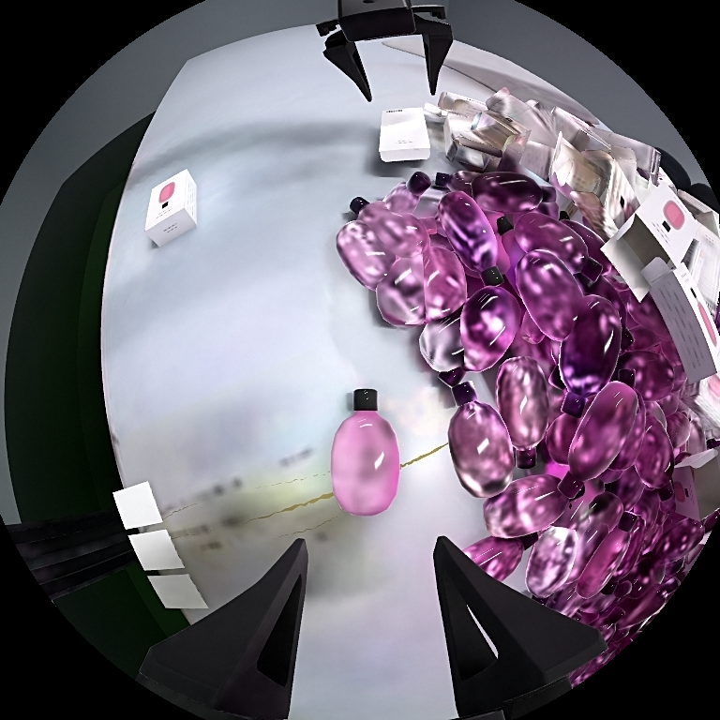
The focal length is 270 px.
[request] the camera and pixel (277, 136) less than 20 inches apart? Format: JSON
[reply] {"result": true}
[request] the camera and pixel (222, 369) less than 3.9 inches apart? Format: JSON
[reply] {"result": false}
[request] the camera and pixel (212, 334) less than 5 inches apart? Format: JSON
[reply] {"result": false}
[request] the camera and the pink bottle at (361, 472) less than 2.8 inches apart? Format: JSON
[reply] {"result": false}
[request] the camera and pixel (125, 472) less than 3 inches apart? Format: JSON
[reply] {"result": false}
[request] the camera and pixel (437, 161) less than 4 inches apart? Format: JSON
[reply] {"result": false}
